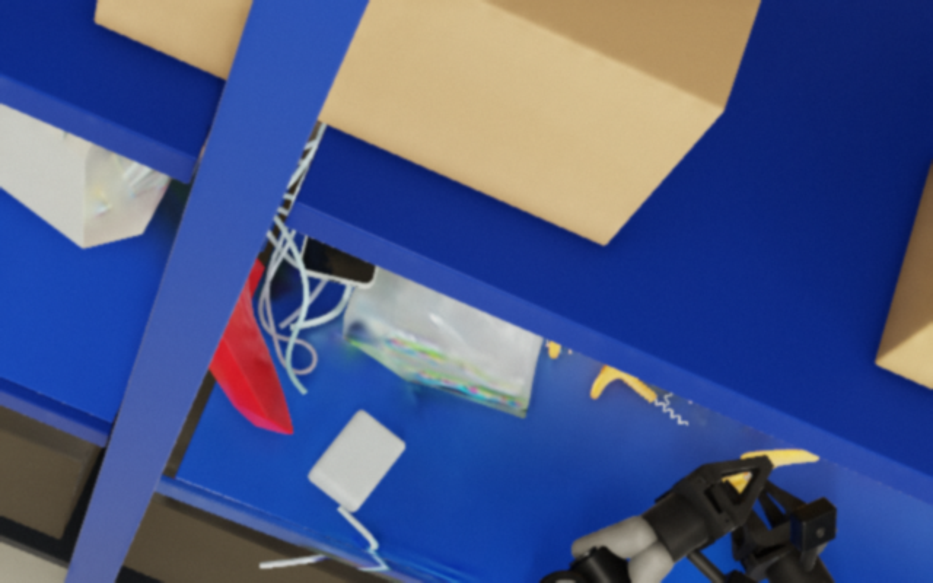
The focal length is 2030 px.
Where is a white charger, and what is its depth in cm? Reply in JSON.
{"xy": [349, 467], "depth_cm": 199.6}
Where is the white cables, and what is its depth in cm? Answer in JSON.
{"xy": [292, 245], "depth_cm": 200.0}
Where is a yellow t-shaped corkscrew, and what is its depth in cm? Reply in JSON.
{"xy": [790, 455], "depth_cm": 199.8}
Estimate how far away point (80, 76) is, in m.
1.35
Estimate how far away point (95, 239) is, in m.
2.00
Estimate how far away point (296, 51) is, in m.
1.09
